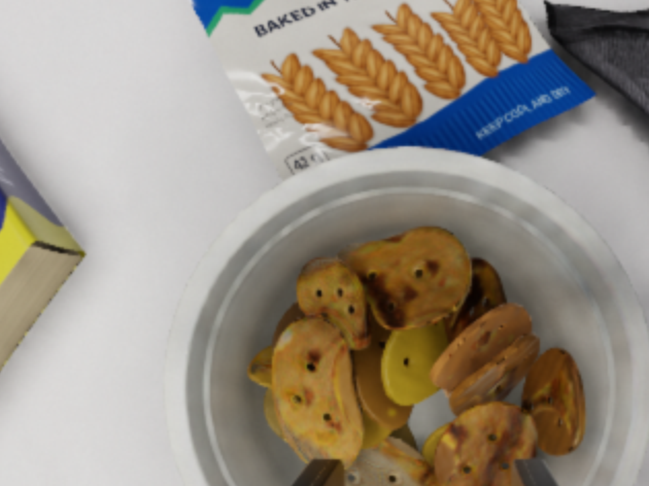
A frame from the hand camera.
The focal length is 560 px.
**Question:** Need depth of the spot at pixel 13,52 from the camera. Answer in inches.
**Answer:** 10.3in.

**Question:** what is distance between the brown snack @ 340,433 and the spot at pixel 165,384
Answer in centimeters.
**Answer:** 6.2cm.

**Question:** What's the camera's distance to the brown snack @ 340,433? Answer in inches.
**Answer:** 7.3in.

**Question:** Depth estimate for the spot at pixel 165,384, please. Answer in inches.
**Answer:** 6.5in.

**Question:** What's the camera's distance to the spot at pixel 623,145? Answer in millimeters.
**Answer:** 221mm.

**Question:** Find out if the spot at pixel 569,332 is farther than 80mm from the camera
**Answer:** Yes.

